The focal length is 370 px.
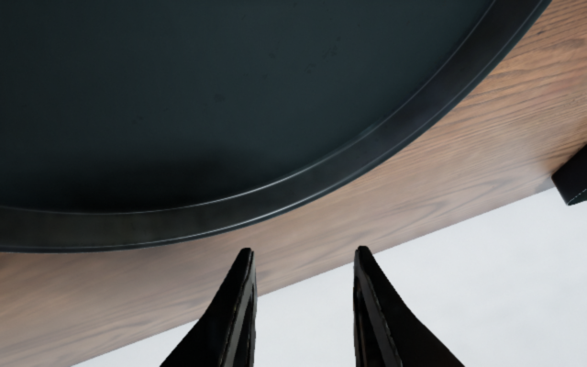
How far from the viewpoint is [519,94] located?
304mm

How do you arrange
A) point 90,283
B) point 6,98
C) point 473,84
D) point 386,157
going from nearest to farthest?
1. point 6,98
2. point 473,84
3. point 386,157
4. point 90,283

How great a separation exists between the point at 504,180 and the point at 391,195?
0.19 m

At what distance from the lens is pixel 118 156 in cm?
20.7

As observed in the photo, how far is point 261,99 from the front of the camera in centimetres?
20.7

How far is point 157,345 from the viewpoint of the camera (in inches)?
20.72

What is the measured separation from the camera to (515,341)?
19.00 inches

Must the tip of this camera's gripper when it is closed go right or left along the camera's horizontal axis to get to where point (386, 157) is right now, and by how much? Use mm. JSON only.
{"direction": "right", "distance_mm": 63}

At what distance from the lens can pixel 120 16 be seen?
0.14m

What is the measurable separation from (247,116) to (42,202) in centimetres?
13.1

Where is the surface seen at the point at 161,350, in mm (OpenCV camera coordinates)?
(-187, 237, 522)

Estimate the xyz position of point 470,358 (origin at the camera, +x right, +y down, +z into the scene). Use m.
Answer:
(0.230, 0.227, 0.479)

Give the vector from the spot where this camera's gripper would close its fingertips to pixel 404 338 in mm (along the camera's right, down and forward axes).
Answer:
(22, 10, -46)

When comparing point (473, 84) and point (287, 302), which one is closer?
point (473, 84)

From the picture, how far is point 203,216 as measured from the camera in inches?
10.70

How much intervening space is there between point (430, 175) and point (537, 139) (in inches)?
4.94

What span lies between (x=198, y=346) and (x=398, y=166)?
286 millimetres

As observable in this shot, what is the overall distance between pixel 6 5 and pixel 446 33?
0.21m

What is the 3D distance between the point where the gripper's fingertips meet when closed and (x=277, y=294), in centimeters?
43.5

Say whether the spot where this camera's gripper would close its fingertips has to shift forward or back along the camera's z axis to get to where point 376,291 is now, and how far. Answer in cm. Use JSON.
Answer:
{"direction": "back", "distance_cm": 3.0}

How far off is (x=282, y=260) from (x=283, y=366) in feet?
0.53

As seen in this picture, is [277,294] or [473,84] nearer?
[473,84]

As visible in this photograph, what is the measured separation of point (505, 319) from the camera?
19.54 inches

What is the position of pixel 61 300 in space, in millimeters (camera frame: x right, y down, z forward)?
(-214, 108, 341)

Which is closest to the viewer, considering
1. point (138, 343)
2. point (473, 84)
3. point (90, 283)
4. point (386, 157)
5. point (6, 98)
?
point (6, 98)

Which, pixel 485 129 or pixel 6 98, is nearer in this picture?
pixel 6 98

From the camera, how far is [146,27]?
15.1 centimetres
